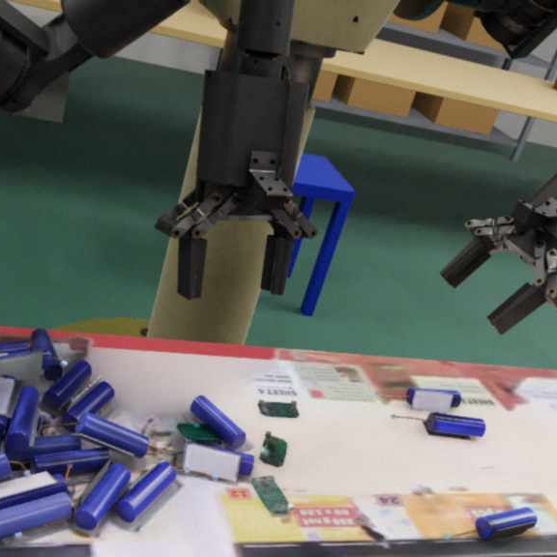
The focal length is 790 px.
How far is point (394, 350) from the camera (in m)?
2.594
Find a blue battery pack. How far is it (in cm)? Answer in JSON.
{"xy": [128, 504], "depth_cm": 62.8}
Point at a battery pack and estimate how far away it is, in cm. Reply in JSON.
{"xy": [11, 393], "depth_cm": 67.3}
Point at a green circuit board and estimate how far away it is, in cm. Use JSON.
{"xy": [272, 495], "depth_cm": 70.9}
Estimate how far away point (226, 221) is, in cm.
111.7
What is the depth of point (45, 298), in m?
2.299
